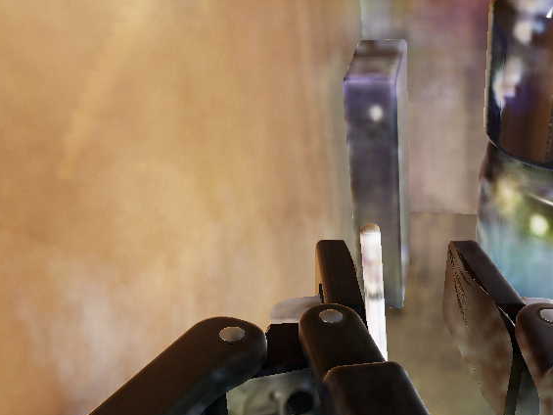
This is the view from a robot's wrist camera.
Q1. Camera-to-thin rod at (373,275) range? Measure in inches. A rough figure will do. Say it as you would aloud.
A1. Seven inches

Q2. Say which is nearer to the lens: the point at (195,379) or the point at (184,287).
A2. The point at (195,379)

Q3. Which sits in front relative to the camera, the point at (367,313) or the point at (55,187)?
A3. The point at (55,187)

